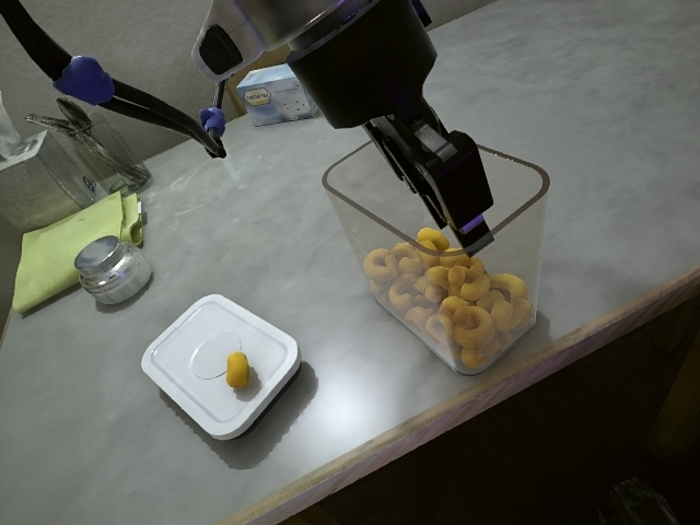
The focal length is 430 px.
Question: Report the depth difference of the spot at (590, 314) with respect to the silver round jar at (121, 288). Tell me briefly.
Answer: Depth difference is -7.2 inches.

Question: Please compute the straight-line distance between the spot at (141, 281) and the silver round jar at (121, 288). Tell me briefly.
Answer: Just about 1.0 inches.

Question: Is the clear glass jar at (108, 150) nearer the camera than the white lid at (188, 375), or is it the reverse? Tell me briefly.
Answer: The white lid, I think.

